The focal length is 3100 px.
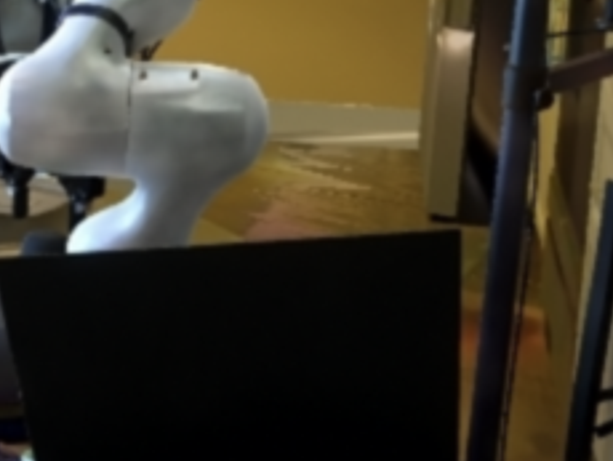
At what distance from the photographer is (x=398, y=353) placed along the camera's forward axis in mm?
2672

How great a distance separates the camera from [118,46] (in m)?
2.869

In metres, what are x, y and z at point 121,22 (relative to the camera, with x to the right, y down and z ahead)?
(-0.171, -0.192, 2.869)

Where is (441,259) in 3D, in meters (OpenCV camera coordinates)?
(0.116, 0.025, 2.676)

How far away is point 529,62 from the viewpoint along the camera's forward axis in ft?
9.158

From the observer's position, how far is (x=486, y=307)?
286.0cm

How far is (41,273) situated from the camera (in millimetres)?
2535

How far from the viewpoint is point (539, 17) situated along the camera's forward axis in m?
2.781

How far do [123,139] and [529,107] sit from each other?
0.370 m

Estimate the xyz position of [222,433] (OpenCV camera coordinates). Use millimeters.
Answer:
(-71, 171, 2618)

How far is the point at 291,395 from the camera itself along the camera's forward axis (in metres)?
2.638

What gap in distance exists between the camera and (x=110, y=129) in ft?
9.279

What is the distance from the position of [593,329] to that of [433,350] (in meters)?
1.041

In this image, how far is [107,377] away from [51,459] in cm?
8.2

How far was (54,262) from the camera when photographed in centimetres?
253.9

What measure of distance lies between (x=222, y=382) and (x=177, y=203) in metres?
0.290
